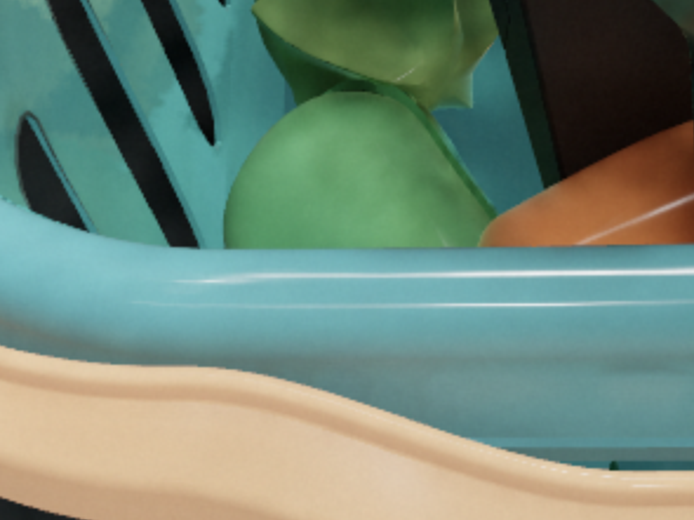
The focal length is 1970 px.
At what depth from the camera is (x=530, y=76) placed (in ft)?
0.841

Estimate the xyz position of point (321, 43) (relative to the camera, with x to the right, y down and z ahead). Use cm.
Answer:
(-0.4, -3.3, 30.2)

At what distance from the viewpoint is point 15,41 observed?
235 mm

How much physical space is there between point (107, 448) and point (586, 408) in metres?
0.041

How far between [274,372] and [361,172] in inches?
4.72

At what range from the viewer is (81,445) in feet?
0.528

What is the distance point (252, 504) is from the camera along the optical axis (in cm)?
15.8

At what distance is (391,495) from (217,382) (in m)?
0.017

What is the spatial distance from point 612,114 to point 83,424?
0.117 metres

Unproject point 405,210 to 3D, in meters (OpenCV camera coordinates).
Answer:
(0.008, -0.007, 0.278)

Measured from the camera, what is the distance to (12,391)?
16.4 centimetres

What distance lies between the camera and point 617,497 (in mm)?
153

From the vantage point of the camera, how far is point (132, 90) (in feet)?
0.928

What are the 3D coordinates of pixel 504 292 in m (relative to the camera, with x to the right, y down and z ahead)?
(0.013, 0.003, 0.162)

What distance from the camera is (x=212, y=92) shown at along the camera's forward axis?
1.081 ft

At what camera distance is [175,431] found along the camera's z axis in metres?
0.161

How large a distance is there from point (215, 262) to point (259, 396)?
0.041ft
